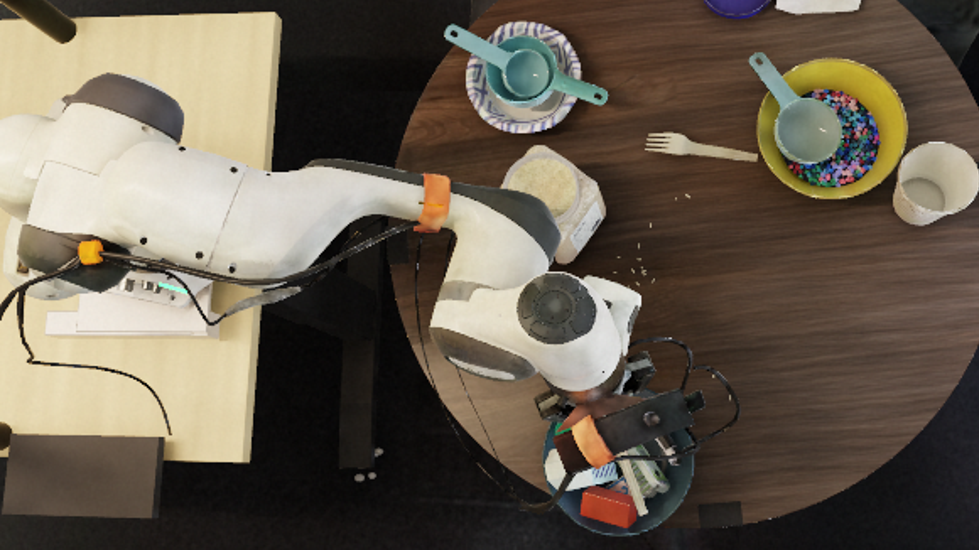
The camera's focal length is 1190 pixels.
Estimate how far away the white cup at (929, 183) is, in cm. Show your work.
Real span ~ 9.2 cm
Edges: (896, 183), (978, 183)
Span in pixels = 978 - 896 = 82 px
Depth = focal length * real span / span in pixels = 1190 * 9.2 / 82 = 133.5 cm
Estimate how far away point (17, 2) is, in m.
1.79
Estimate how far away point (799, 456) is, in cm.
141.5
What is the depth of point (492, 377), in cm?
116.3
